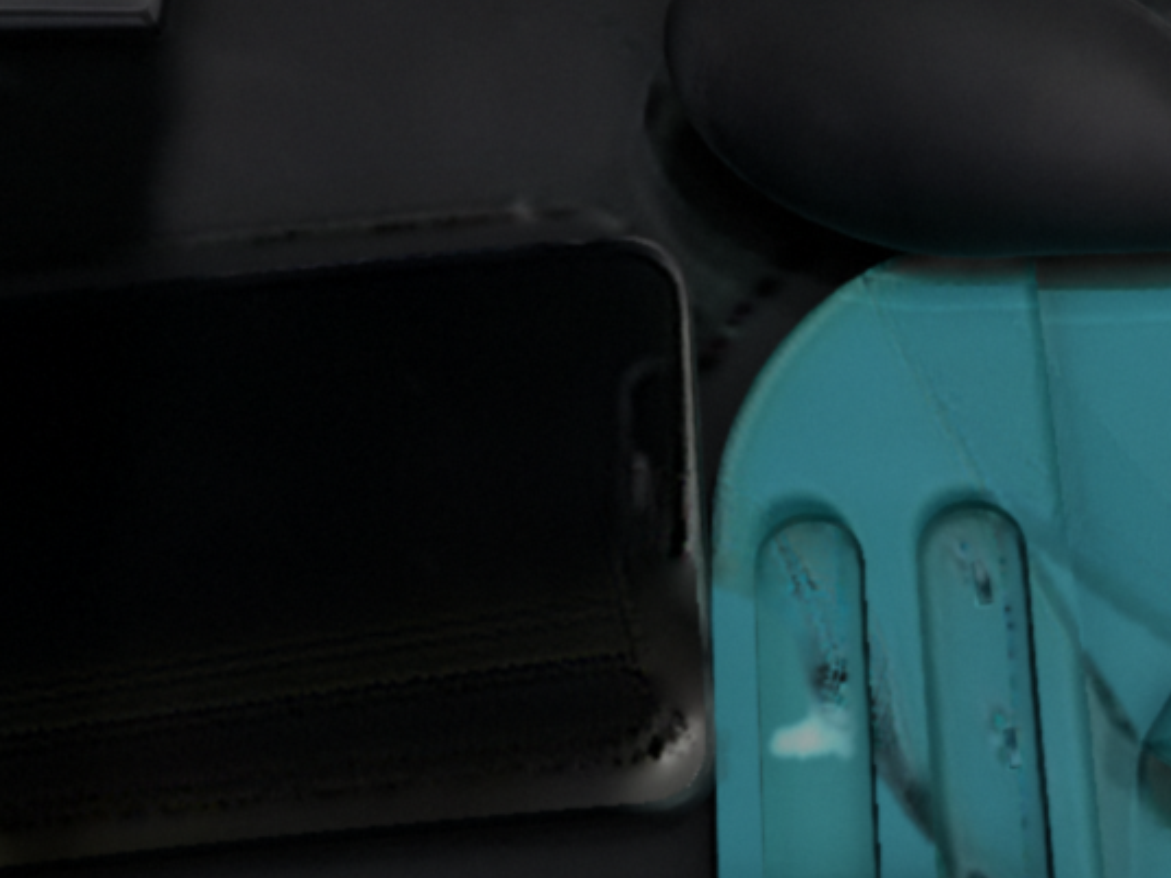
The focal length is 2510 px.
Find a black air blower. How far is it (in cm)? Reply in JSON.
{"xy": [936, 84], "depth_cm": 29.4}
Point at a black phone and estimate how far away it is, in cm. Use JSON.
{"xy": [339, 464], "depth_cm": 30.9}
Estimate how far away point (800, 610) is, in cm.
30.2
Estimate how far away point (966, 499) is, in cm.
30.3
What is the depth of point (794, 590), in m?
0.303
